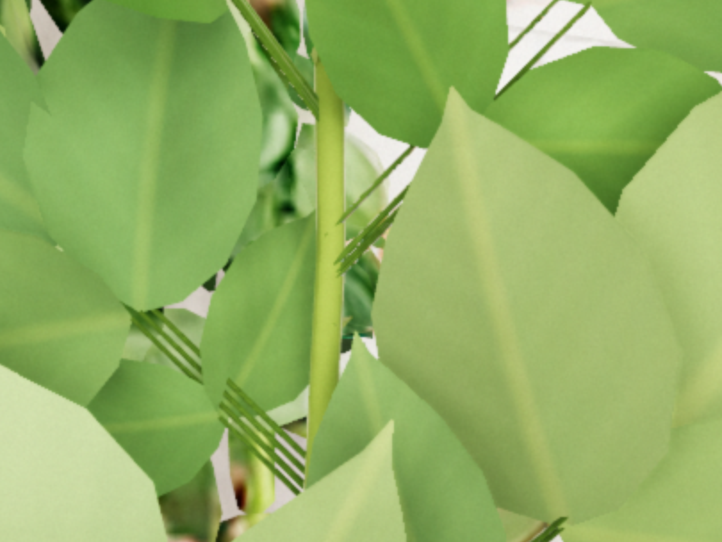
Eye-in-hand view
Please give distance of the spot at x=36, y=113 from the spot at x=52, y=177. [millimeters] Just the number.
7
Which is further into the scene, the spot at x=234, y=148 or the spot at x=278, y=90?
spot at x=278, y=90
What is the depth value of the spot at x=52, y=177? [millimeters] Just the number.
61
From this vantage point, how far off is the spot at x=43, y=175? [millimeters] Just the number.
60
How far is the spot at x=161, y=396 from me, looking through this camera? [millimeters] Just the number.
65
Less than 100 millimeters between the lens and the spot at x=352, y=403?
yes
